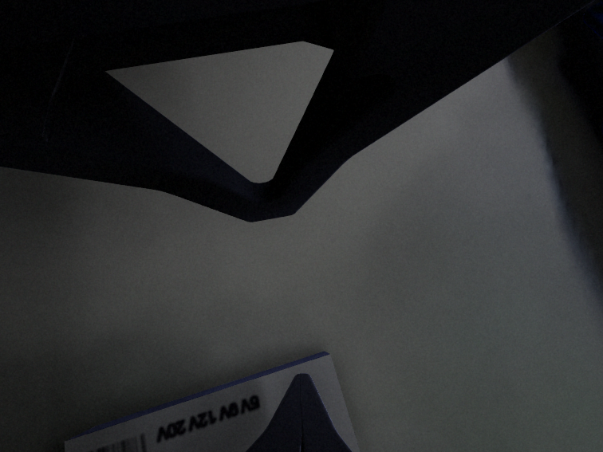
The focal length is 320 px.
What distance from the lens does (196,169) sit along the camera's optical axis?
0.056 m

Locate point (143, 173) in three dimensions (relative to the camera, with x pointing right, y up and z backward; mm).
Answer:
(-23, 8, -47)

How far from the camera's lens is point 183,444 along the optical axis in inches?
4.45

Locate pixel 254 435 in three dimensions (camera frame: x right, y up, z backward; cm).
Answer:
(-1.7, -7.5, -11.5)

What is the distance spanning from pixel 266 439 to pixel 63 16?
7.2 centimetres

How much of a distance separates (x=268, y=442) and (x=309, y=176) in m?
0.054

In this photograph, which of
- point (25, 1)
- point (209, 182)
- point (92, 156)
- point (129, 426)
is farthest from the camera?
point (129, 426)

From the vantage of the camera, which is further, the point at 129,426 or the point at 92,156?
the point at 129,426

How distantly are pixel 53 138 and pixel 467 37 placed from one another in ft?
0.134

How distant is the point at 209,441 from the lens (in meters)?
0.114

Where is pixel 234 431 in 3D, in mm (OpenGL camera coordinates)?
(-24, -74, -115)

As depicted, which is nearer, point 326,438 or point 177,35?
point 177,35

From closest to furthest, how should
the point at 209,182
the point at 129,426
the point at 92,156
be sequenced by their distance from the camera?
the point at 92,156 → the point at 209,182 → the point at 129,426

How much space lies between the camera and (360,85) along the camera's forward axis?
40 mm

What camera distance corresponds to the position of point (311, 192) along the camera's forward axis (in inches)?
2.94

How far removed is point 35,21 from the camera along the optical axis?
0.059 feet

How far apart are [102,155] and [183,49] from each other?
1.7 cm

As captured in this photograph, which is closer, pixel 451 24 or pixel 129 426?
pixel 451 24

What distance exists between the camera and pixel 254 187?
0.077 meters

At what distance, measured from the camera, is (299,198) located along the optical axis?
7.7cm

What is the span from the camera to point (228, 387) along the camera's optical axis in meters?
0.119

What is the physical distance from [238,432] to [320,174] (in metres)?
0.102
